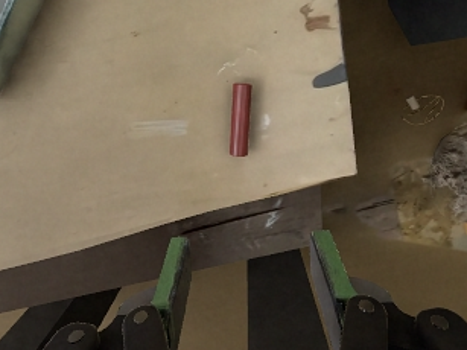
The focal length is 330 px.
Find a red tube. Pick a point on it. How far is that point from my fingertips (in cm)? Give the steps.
Where the fingertips would meet: pixel (249, 250), depth ≈ 15.4 cm
Red tube: pixel (241, 119), depth ≈ 29.7 cm
Ahead = object depth - fingertip depth = 29.7 - 15.4 = 14.3 cm
Right of the fingertips ≈ 0.0 cm
Down from the fingertips ≈ -6.4 cm
Total distance = sqrt(ahead^2 + right^2 + down^2) = sqrt(14.3^2 + 0.0^2 + (-6.4)^2) = 15.7 cm
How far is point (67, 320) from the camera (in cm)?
84.3
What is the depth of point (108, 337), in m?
0.105
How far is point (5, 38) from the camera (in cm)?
27.8
